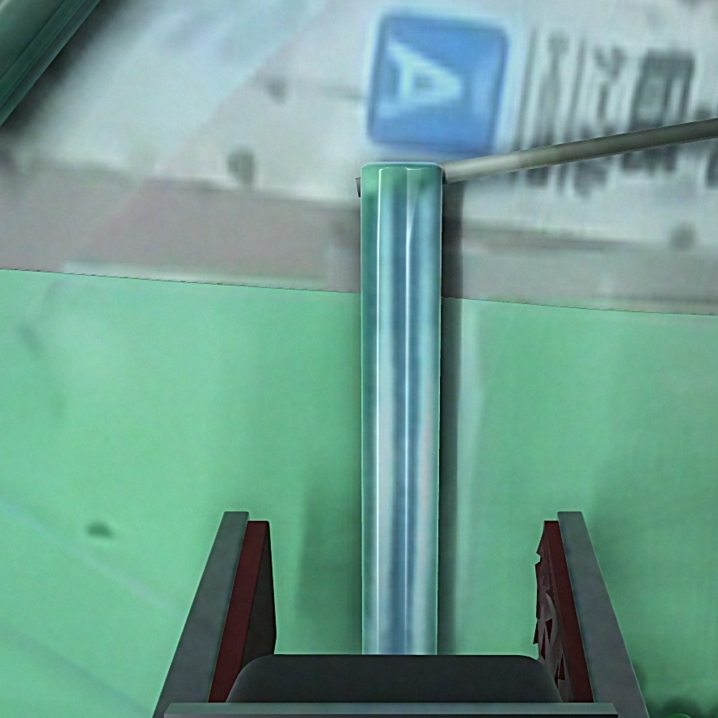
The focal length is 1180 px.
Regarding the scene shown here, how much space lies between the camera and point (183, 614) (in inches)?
7.83

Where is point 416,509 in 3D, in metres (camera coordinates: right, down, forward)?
(0.009, 0.023, 0.181)

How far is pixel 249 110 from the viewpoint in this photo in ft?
0.592

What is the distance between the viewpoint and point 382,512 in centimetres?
18.1

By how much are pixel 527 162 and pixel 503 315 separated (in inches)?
1.00

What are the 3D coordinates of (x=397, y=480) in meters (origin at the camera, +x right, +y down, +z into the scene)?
(0.006, 0.019, 0.181)

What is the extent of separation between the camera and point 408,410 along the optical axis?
17.8 centimetres

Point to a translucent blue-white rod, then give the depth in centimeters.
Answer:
[395, 518], 18.2 centimeters

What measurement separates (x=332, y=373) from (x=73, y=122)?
0.055m

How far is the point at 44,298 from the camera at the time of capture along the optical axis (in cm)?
18.8

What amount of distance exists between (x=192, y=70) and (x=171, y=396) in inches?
2.01

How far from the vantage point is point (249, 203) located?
0.601 ft

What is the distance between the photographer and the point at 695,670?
19.6 centimetres

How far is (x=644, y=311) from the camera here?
7.25 inches

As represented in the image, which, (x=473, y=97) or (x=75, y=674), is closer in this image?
(x=473, y=97)

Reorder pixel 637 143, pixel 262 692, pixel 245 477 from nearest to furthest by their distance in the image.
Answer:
pixel 262 692 → pixel 637 143 → pixel 245 477

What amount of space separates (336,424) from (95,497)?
1.65 inches

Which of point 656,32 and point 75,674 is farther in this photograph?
point 75,674
